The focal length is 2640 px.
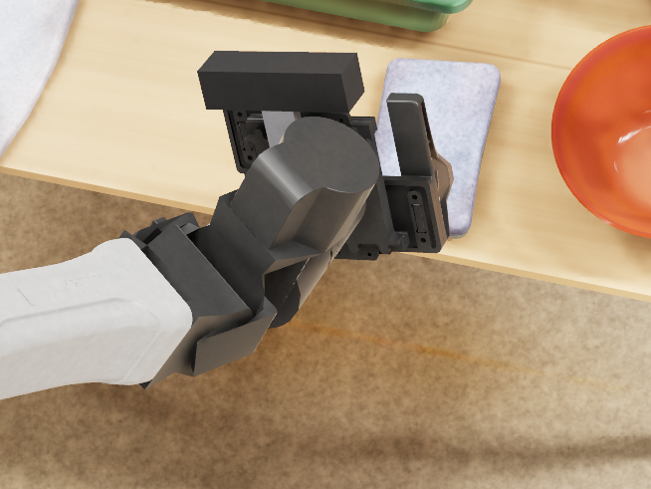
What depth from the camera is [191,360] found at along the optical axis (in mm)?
1444

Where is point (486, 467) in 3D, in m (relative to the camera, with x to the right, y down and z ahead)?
(0.127, 0.177, 2.090)

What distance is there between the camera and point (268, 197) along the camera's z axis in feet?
4.68

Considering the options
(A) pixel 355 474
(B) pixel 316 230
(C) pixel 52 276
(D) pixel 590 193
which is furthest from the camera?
(A) pixel 355 474

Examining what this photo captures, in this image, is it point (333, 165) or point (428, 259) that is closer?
point (333, 165)

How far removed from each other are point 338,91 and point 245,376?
691 millimetres

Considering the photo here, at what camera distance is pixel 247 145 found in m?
1.59

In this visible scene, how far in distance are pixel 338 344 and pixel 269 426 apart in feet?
0.29

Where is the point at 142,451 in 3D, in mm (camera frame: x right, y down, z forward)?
(-147, 167, 2127)

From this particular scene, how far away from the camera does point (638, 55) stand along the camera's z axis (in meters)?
1.66

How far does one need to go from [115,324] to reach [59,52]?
432 mm

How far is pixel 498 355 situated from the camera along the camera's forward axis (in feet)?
6.96

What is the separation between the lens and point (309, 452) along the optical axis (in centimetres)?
211.1

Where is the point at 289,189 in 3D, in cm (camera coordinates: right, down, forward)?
(-1.9, -2.9, 141.6)

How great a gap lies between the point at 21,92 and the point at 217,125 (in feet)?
0.43

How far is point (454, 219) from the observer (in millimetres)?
1661

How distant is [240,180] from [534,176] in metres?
0.19

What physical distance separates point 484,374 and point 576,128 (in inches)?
19.56

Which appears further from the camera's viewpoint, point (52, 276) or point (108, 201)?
point (108, 201)

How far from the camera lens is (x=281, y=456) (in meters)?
2.11

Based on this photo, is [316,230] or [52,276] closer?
[52,276]

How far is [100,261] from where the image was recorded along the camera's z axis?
1.39m

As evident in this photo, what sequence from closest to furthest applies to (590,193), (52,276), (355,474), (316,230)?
(52,276), (316,230), (590,193), (355,474)
